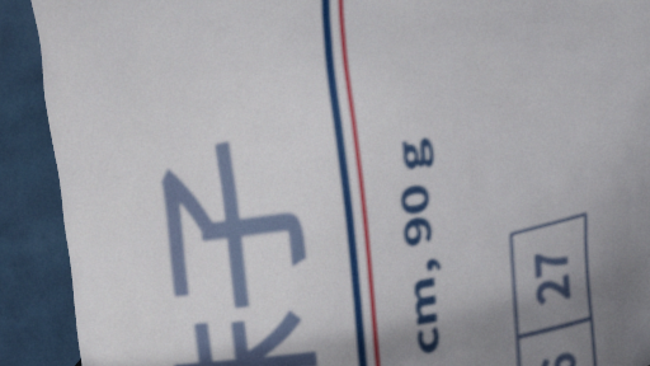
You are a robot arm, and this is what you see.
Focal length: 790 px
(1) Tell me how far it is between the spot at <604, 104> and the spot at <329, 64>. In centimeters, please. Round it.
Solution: 4cm.
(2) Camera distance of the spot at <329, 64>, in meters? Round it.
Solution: 0.10m.
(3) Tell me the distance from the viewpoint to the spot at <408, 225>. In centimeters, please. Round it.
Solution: 10cm.
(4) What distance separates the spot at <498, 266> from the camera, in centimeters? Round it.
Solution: 11cm.
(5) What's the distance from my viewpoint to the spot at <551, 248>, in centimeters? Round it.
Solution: 11cm.
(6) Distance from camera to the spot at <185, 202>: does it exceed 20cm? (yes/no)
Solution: No.
